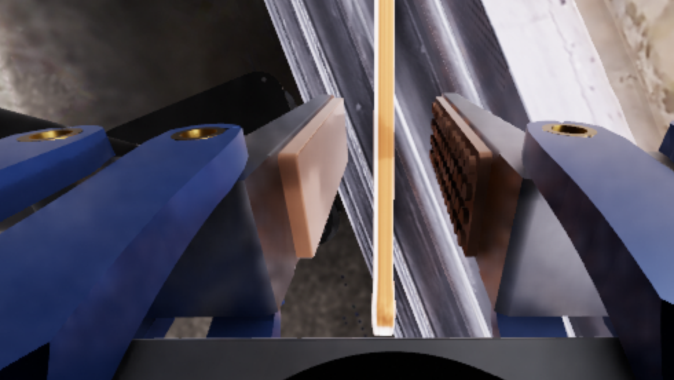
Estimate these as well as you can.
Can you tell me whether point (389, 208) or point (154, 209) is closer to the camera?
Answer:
point (154, 209)
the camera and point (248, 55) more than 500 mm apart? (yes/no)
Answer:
Yes
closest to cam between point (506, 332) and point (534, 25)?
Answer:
point (506, 332)
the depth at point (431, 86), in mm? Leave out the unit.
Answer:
138
